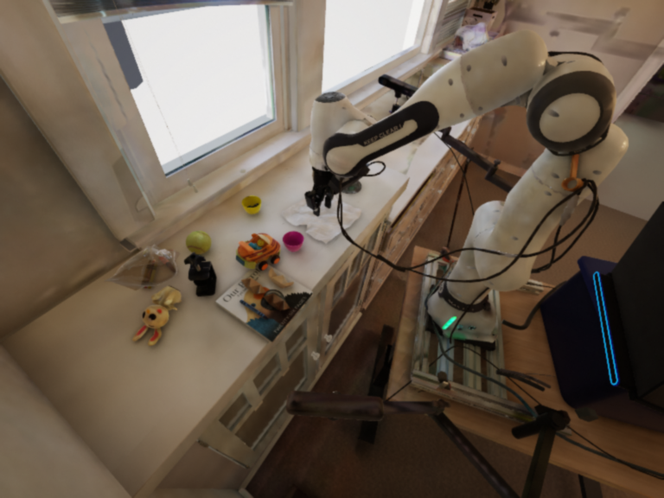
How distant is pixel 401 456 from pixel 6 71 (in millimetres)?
1837

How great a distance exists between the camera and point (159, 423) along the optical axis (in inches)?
21.87

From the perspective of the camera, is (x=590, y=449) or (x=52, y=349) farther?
(x=590, y=449)

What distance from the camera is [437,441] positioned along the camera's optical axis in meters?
1.495

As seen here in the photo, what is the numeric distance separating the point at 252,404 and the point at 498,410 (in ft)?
2.277

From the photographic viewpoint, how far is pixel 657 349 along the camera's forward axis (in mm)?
587

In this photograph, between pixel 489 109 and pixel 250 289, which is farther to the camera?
pixel 250 289

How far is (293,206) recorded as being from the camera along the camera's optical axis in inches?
37.92

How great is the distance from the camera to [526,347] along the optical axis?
95.3 centimetres

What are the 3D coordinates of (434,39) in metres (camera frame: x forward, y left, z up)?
(1.920, -0.671, 1.373)

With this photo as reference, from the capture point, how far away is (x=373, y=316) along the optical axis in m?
1.938

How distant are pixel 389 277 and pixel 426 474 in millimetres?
1143

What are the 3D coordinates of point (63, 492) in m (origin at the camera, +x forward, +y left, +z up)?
(0.362, 0.332, -0.301)

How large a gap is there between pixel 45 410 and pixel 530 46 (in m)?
1.003

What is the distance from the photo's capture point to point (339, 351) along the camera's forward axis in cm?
176.9

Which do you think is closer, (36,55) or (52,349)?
(36,55)

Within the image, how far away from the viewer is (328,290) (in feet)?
3.108

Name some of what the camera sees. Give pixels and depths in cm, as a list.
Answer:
- orange toy car [270,245]: 77.6 cm
- clear plastic bag [162,266]: 71.5 cm
- book [265,328]: 68.0 cm
